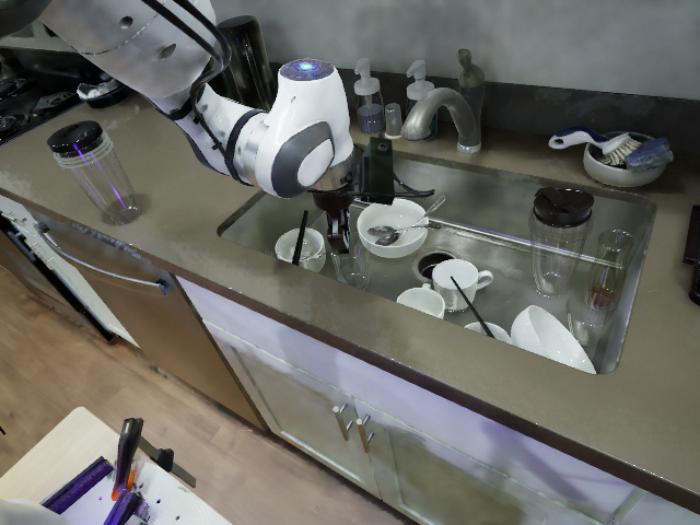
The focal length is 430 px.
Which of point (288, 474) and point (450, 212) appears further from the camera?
point (288, 474)

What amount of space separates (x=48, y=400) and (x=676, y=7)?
226.7 cm

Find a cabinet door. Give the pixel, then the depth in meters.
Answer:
(291,410), 1.126 meters

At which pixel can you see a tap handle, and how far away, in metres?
[469,77], 0.812 metres

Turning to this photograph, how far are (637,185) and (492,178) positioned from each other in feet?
0.84

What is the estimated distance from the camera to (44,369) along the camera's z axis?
189.3 centimetres

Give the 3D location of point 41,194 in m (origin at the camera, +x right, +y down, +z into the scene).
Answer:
(-0.779, -0.172, 1.097)

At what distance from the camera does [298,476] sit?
140.5 centimetres

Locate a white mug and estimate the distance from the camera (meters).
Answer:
(457, 269), 0.871 meters

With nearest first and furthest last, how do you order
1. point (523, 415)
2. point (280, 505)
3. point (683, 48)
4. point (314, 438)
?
point (523, 415)
point (683, 48)
point (314, 438)
point (280, 505)

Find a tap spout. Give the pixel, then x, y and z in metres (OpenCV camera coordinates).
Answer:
(453, 101), at (0.187, -0.292, 0.787)

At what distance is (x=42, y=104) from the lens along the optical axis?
4.979 ft

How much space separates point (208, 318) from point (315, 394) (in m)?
0.29

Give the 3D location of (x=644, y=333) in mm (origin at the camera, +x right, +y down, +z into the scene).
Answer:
(386, 92, 569)

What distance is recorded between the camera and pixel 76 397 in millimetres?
1760

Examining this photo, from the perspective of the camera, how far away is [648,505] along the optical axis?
1.651 ft

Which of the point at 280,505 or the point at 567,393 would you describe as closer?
the point at 567,393

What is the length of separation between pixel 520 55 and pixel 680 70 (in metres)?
0.27

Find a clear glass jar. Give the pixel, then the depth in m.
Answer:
(608,271), 0.746 m

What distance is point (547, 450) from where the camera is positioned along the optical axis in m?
0.55

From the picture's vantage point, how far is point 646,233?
786mm

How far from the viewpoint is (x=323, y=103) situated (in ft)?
1.77
